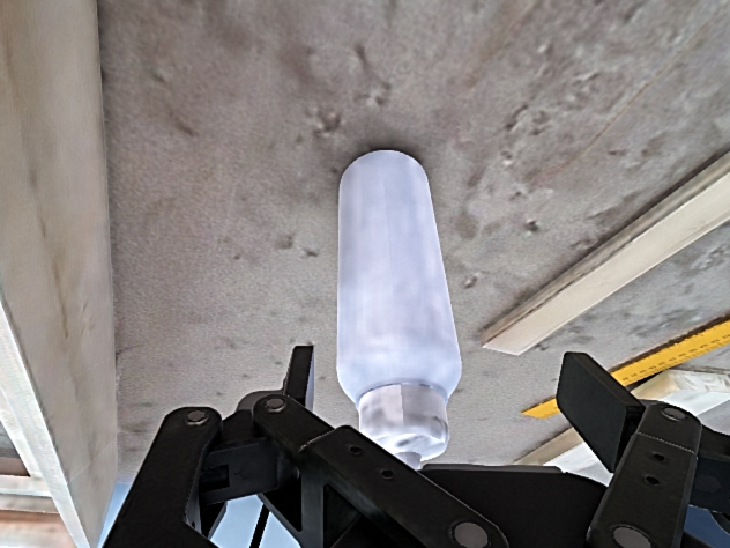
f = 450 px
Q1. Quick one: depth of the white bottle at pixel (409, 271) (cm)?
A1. 20.2 cm.

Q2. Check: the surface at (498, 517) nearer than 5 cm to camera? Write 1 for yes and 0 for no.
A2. 0

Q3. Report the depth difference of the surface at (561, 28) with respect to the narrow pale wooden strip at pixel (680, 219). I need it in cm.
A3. -8.0 cm.

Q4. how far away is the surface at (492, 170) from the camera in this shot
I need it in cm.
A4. 28.4 cm.

